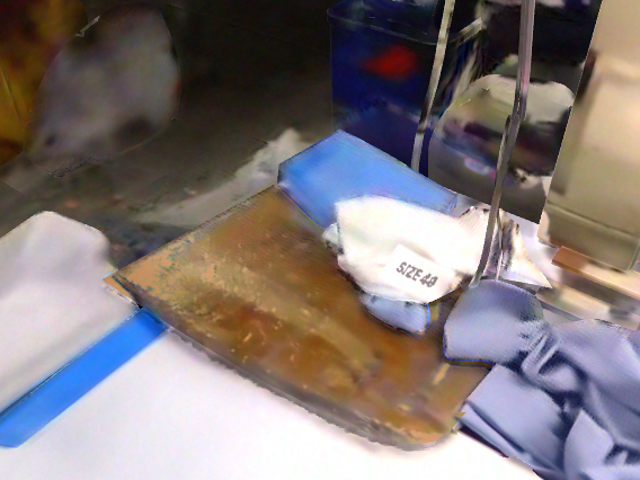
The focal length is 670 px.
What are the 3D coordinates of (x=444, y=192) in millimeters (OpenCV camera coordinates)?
(201, -77, 1082)

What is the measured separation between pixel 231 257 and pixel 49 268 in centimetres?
30.0

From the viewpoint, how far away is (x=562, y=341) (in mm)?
858

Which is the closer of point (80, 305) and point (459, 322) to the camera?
point (459, 322)

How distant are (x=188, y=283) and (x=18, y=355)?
247mm

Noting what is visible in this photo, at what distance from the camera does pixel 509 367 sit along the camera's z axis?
0.842 m

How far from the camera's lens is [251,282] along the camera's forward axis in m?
0.968

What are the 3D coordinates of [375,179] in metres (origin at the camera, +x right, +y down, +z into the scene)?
(0.094, -0.102, 1.130)

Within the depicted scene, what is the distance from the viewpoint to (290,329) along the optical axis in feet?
2.926

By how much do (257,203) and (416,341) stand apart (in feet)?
1.285

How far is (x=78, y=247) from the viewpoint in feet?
3.477

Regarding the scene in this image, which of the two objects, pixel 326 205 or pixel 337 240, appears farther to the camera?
pixel 326 205

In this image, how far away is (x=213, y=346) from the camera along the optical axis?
2.862 feet

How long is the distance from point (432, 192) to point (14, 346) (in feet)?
2.193

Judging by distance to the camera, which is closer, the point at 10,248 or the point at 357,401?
the point at 357,401

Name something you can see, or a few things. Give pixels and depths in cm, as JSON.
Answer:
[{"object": "brown cardboard sheet", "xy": [243, 298], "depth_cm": 94.0}, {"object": "white rag", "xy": [417, 243], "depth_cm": 98.2}]

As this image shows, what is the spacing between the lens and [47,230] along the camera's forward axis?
1.093 metres

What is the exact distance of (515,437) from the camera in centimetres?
77.7
